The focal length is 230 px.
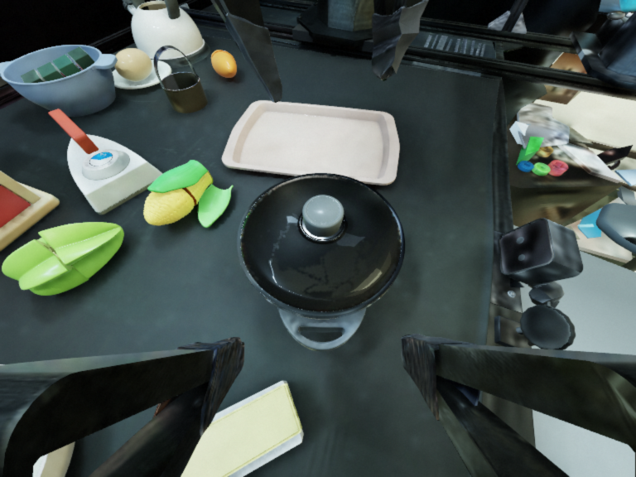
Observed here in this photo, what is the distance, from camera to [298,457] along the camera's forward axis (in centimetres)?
15.3

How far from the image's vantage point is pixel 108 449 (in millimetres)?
155

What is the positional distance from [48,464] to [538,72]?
741mm

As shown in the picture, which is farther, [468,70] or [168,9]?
[468,70]

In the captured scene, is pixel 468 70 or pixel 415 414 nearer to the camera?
pixel 415 414

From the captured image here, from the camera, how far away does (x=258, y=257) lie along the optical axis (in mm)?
151

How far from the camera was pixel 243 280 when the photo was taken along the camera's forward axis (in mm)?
218

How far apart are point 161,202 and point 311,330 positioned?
0.598 ft

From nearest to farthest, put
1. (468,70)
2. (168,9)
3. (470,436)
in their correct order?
(470,436)
(168,9)
(468,70)

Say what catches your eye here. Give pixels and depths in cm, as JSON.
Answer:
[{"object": "shallow rectangular tray", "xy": [269, 138], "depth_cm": 32.6}, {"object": "toy vegetable", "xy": [207, 215], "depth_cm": 25.2}, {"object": "green toy star fruit", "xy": [40, 269], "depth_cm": 18.5}, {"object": "large black pot lid", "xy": [354, 230], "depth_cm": 16.0}]

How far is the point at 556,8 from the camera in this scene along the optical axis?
1.600 ft

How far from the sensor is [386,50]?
0.116 meters

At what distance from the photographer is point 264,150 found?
313 millimetres

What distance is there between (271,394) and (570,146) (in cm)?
92.5

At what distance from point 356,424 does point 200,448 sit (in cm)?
9.9

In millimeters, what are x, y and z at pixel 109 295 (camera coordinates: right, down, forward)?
(-188, 51, 209)

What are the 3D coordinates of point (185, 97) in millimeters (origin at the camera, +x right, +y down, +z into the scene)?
(-195, -208, 343)

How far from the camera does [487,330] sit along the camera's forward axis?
0.639 ft
